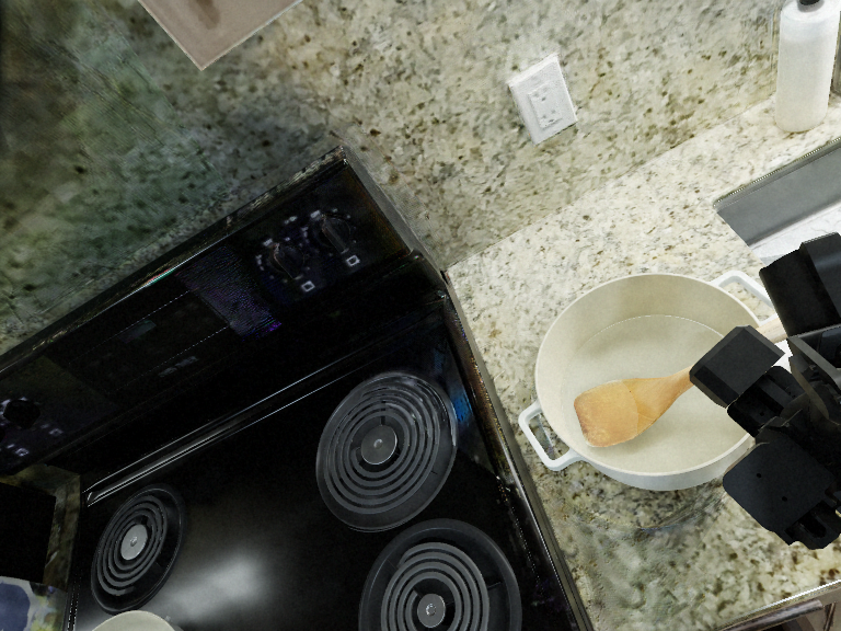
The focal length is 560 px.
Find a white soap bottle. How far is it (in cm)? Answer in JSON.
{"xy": [816, 27], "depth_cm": 67.3}
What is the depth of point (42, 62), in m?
0.583
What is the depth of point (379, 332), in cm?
87.5
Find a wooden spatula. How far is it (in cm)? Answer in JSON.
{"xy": [666, 392], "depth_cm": 64.8}
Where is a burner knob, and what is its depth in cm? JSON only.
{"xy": [281, 260], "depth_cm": 70.2}
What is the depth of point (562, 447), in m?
0.724
